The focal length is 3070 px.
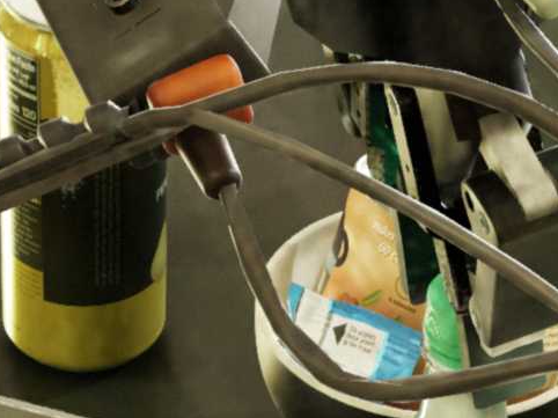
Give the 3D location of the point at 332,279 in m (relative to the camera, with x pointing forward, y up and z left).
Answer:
(0.981, -0.023, -0.017)

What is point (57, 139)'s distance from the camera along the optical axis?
0.655m

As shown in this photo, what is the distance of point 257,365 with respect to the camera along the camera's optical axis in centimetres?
106.6

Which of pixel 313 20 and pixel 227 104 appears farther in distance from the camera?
pixel 313 20

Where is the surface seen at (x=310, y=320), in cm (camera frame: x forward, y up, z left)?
(94.9, -3.4, -1.0)

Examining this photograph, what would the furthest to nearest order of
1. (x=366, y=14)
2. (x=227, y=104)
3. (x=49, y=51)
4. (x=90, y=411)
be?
(x=90, y=411) > (x=49, y=51) > (x=366, y=14) > (x=227, y=104)

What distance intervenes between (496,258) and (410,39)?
0.132 meters

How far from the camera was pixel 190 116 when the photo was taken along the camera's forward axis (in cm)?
64.2

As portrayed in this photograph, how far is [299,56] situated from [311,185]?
0.086 meters

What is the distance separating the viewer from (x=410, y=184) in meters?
0.782

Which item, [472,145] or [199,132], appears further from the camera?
[472,145]

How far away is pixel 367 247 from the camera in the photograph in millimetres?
965

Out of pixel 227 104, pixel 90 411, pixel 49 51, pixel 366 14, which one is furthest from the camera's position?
pixel 90 411

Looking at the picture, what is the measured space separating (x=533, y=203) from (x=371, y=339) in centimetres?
21.2

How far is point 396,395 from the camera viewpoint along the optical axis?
610 mm

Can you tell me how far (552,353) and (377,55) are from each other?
0.521ft

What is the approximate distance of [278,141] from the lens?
0.635 meters

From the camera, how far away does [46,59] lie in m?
0.977

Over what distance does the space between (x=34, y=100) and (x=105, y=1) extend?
0.314 metres

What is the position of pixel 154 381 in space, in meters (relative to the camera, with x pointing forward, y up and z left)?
(1.057, -0.059, 0.043)

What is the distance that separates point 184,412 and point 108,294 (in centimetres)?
4.9

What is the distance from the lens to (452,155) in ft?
2.501
